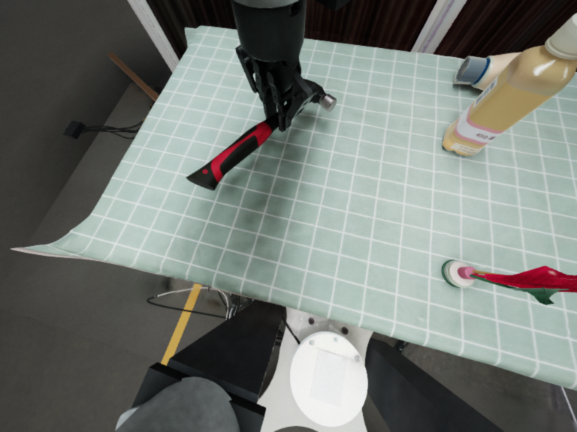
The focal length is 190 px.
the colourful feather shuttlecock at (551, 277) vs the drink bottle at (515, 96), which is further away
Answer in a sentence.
Between the colourful feather shuttlecock at (551, 277) and the drink bottle at (515, 96), the more distant from the lens is the drink bottle.
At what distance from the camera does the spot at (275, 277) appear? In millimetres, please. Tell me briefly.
The spot at (275, 277) is at a depth of 304 mm.
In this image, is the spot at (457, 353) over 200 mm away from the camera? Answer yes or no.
Yes
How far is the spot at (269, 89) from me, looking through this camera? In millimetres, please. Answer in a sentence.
Looking through the camera, the spot at (269, 89) is about 302 mm away.
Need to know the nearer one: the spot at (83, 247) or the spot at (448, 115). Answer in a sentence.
Of the spot at (83, 247) and the spot at (448, 115), the lower depth value goes to the spot at (83, 247).
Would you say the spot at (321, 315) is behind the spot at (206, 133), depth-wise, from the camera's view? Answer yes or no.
No
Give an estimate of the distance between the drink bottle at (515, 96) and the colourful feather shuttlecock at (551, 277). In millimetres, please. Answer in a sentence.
The drink bottle at (515, 96) and the colourful feather shuttlecock at (551, 277) sit about 230 mm from each other.
